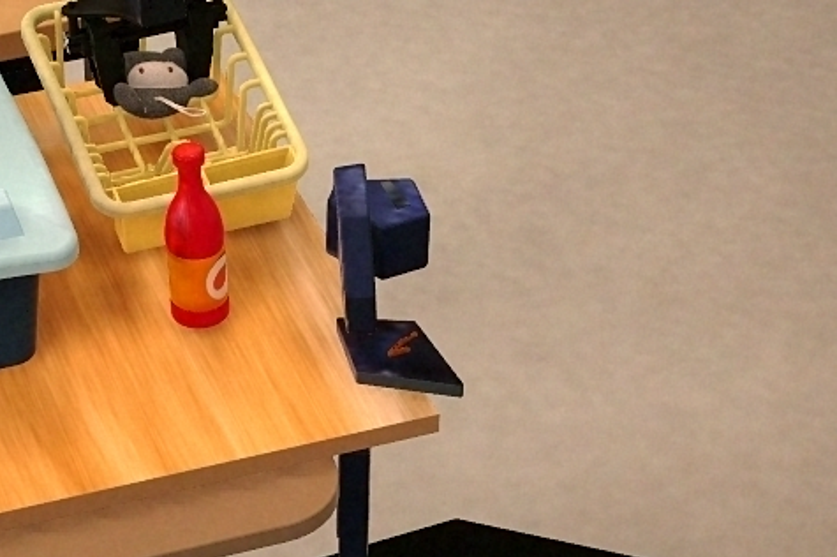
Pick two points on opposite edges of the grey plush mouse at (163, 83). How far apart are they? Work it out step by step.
True span ≈ 6.1 cm
Edge pixels: (114, 87), (216, 79)
Span in pixels = √((216 − 114)² + (87 − 79)²) = 102 px
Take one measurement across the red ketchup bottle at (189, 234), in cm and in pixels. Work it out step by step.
True span ≈ 3.2 cm
Edge pixels: (164, 237), (223, 232)
Span in pixels = √((223 − 164)² + (237 − 232)²) = 59 px
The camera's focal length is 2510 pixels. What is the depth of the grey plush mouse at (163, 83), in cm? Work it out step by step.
Depth = focal length × true span / span in pixels = 2510 × 6.1 / 102 = 150.1 cm
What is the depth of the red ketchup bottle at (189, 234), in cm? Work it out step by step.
Depth = focal length × true span / span in pixels = 2510 × 3.2 / 59 = 136.1 cm
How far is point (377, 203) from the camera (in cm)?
137.2
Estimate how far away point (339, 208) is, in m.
1.363
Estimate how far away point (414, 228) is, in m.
1.364
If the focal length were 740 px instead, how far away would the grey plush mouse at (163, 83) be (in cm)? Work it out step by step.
Depth = focal length × true span / span in pixels = 740 × 6.1 / 102 = 44.3 cm
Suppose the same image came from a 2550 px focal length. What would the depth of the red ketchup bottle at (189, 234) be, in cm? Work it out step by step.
Depth = focal length × true span / span in pixels = 2550 × 3.2 / 59 = 138.3 cm
